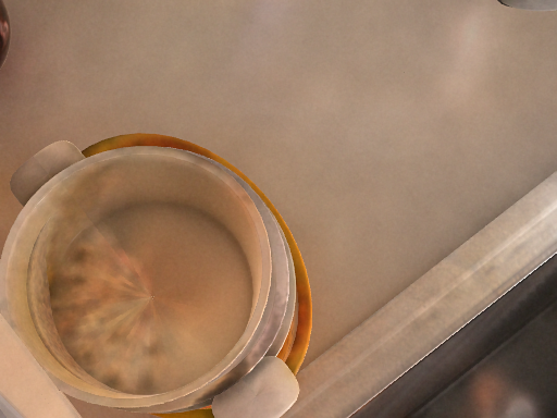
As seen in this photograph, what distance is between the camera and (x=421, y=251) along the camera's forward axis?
1.51 metres

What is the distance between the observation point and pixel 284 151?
153.6cm

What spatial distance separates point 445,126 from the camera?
153.6 centimetres

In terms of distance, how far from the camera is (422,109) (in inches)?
60.68

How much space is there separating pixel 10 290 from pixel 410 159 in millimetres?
356

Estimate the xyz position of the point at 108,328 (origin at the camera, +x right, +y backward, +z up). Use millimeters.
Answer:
(-125, -1396, -88)

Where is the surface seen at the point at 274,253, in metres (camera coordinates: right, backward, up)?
(-0.003, -1.382, -0.032)

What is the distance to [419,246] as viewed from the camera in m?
1.51

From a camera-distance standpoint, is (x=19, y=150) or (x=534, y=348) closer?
(x=19, y=150)

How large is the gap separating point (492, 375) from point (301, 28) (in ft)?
1.18

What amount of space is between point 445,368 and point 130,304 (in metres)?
0.33

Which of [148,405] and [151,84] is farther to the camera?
[151,84]

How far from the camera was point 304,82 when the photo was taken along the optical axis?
5.091 ft

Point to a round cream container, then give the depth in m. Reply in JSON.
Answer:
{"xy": [149, 216], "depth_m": 1.426}

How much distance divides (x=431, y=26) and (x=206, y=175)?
0.28 m

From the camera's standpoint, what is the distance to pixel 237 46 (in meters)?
1.56

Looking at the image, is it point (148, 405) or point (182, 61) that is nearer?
point (148, 405)

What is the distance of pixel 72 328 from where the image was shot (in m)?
1.40
